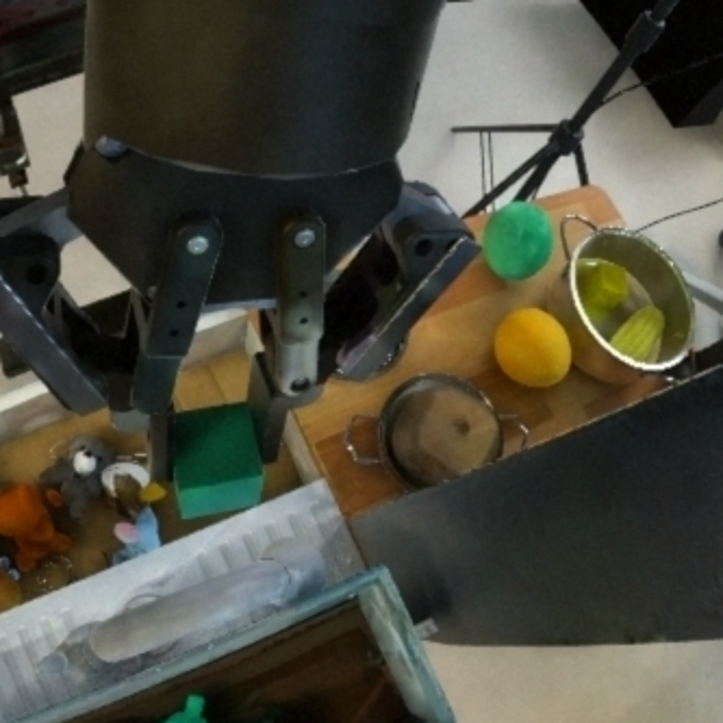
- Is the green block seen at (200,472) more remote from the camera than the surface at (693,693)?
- no
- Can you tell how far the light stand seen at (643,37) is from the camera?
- approx. 0.719 m
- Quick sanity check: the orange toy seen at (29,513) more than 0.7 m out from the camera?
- no
